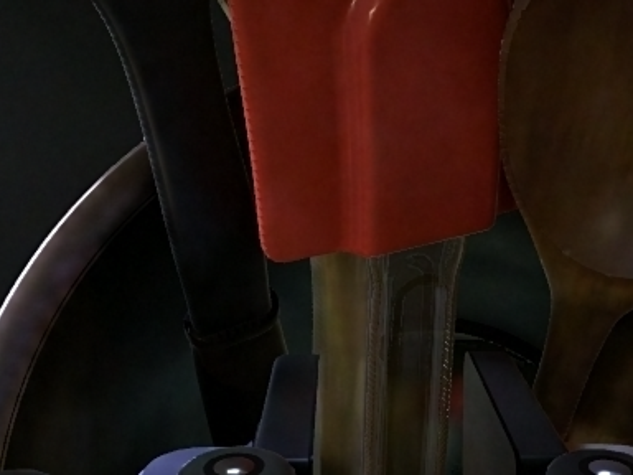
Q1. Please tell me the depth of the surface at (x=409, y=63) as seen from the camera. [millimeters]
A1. 106

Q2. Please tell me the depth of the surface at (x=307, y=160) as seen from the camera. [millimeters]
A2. 114

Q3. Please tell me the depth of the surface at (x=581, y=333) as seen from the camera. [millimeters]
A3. 131

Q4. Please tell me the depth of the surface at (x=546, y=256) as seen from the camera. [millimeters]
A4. 126

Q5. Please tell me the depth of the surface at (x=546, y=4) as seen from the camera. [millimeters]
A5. 100

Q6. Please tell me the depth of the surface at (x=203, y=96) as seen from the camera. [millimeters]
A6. 122

